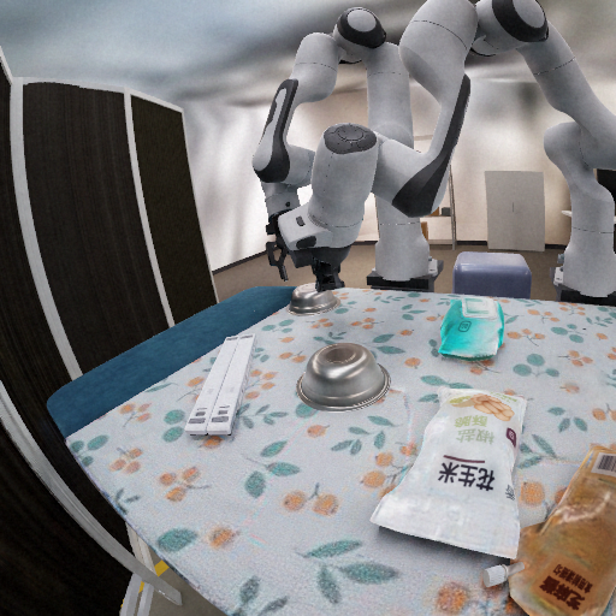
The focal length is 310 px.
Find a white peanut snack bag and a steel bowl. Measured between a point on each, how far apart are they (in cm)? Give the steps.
White peanut snack bag: at (471, 496), depth ≈ 18.4 cm
Steel bowl: at (302, 295), depth ≈ 67.8 cm
Difference in the image plane ≈ 22.3 cm
Depth difference = 67.8 - 18.4 = 49.4 cm
Distance = √(difference in the image plane² + depth difference²) = √(22.3² + 49.4²) = 54.2 cm
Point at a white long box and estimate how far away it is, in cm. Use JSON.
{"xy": [223, 407], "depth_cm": 37.3}
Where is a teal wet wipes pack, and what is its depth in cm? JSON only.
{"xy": [463, 338], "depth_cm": 42.3}
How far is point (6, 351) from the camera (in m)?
0.395
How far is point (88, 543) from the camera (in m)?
0.390
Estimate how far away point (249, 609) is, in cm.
14.4
